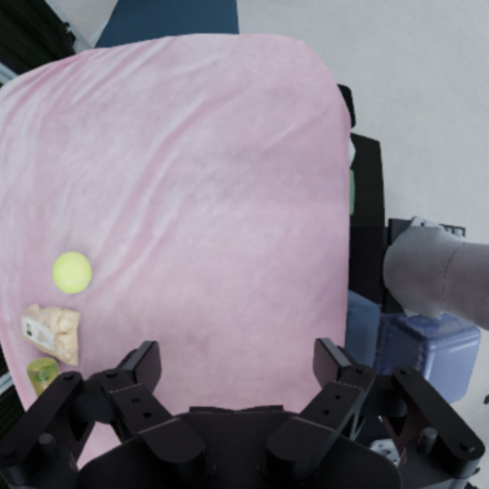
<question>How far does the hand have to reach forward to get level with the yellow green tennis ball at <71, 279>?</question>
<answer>around 20.9 cm</answer>
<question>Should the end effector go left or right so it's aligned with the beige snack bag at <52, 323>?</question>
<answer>left</answer>
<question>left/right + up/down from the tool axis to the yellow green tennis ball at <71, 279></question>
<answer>left 24.5 cm; up 0.6 cm</answer>
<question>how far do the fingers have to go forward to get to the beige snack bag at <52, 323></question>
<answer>around 24.6 cm</answer>
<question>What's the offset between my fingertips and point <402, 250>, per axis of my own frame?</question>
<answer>right 27.1 cm; up 4.6 cm; forward 25.2 cm</answer>
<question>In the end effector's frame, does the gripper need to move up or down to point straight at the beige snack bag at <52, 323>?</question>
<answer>down</answer>
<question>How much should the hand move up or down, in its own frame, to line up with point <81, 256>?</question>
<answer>up 3.8 cm</answer>
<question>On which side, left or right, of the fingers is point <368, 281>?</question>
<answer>right</answer>
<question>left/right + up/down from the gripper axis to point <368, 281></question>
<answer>right 25.2 cm; down 1.9 cm</answer>
